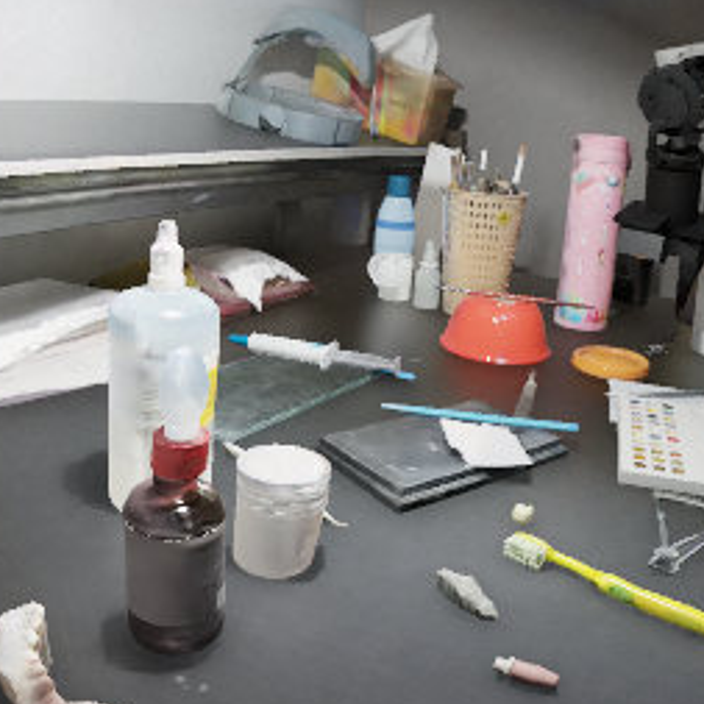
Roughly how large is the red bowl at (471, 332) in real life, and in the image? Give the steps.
Real span ≈ 9.7 cm
Edges: (448, 324), (544, 336)
Span in pixels = sqrt((544 - 448)^2 + (336 - 324)^2) = 97 px
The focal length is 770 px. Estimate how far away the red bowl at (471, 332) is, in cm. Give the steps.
Distance from the camera = focal length * real span / span in pixels = 770 * 9.7 / 97 = 77.0 cm
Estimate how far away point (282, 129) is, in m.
0.832
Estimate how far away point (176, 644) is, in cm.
29.0
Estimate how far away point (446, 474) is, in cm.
44.7
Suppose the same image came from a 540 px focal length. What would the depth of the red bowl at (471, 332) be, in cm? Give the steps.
Distance from the camera = focal length * real span / span in pixels = 540 * 9.7 / 97 = 54.0 cm
